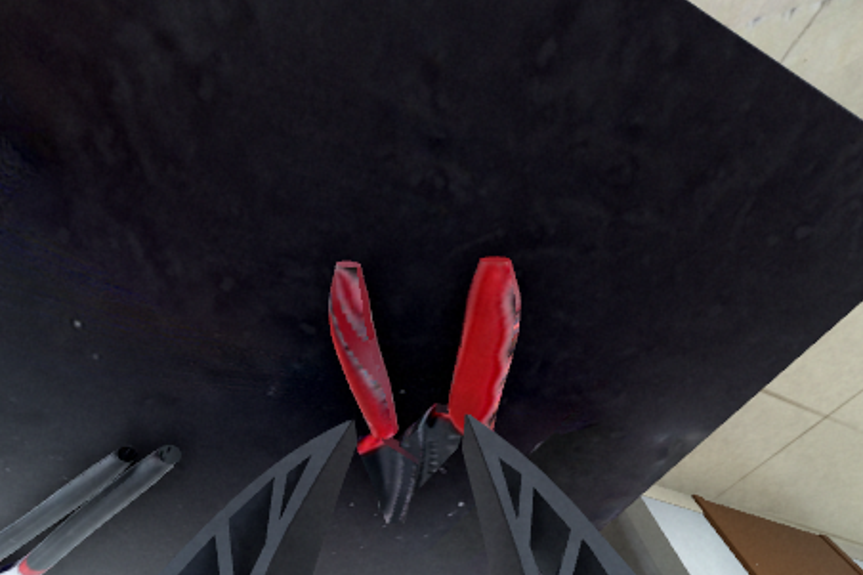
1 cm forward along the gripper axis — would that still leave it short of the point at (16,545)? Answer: yes
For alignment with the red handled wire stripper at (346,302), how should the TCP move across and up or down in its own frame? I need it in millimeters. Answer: left: 21, up: 36
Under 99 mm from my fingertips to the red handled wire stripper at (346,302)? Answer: yes
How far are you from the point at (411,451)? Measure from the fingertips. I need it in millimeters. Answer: 46
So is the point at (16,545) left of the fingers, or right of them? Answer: left
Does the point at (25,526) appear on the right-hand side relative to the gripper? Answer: no
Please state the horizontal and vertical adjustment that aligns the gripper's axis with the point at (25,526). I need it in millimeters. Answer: left: 196, down: 91
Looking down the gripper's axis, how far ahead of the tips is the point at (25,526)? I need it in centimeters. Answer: 2.1
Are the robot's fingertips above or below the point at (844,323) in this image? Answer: below
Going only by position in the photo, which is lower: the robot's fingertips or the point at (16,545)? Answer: the point at (16,545)
